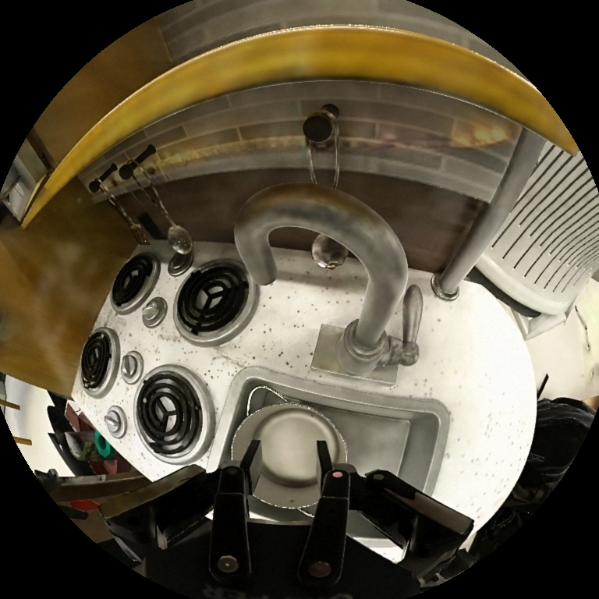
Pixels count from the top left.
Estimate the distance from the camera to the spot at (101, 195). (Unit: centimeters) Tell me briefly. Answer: About 24.0 cm from the camera.
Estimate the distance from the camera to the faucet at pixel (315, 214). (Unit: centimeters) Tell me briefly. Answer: About 7.5 cm from the camera.
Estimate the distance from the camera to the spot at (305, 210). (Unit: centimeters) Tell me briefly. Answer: About 7.5 cm from the camera.
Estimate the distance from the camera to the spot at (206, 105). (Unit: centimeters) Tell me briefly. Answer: About 11.9 cm from the camera.
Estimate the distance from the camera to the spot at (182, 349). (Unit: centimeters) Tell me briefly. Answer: About 25.9 cm from the camera.
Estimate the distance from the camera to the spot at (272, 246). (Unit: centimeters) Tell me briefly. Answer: About 31.8 cm from the camera.
